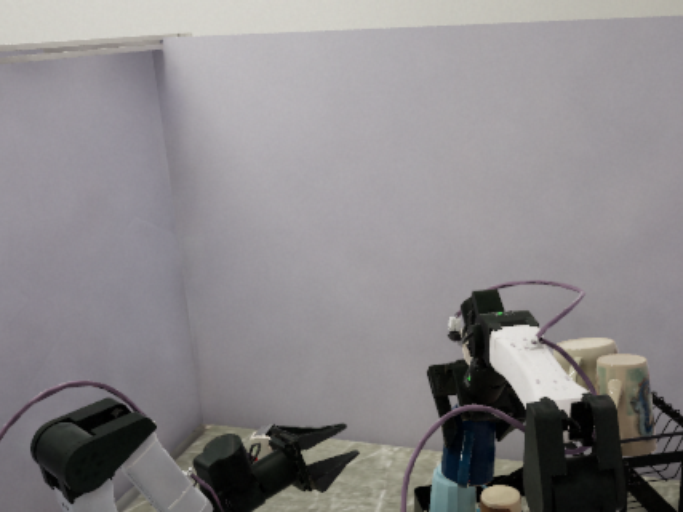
> Pick the nearer of pixel (111,488) and pixel (680,199).
a. pixel (680,199)
b. pixel (111,488)
b. pixel (111,488)
> Am I right that pixel (239,396) is closer to the camera than the black dish rack seen at (650,495), or not?
a. No
b. Yes
a. No
> quick q: pixel (666,53) farther from cam than pixel (336,287)?
a. No
b. Yes
a. No
> Quick one: depth of pixel (146,114)?
a. 5.6 ft
b. 11.8 ft
c. 2.6 ft
a. 5.6 ft
> Camera-to-pixel (634,103) range?
a. 9.8 ft
b. 4.6 ft
c. 43.2 ft
d. 20.5 ft
b. 4.6 ft
> What's the as-the-crow-flies distance from the black dish rack seen at (650,495) to pixel (146,114)?
a. 1.1 ft
b. 4.0 ft
c. 2.1 ft
b. 4.0 ft
